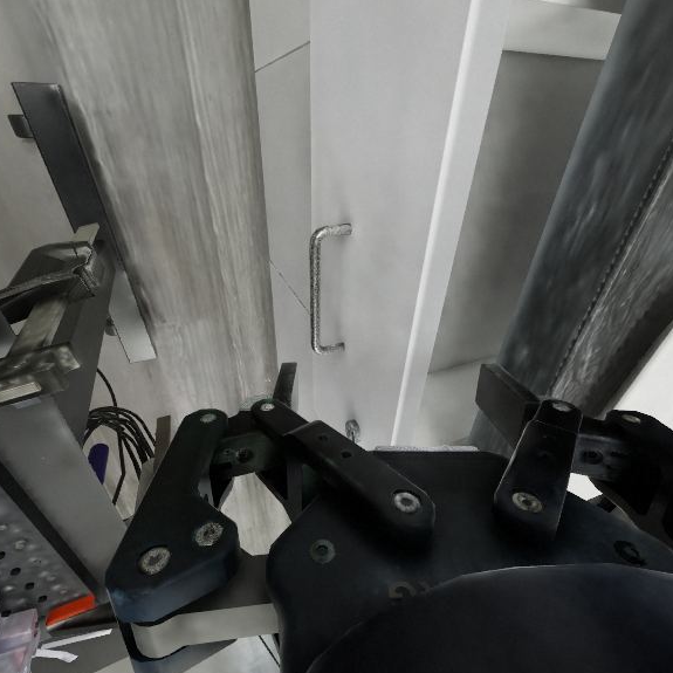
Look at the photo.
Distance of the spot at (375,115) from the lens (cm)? 18.0
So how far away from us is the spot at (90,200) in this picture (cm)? 67.0
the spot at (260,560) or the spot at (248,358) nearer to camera spot at (260,560)
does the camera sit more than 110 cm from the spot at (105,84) No
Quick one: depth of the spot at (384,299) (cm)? 20.9
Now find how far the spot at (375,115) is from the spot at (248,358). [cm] 102.9
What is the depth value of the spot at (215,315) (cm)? 100.4
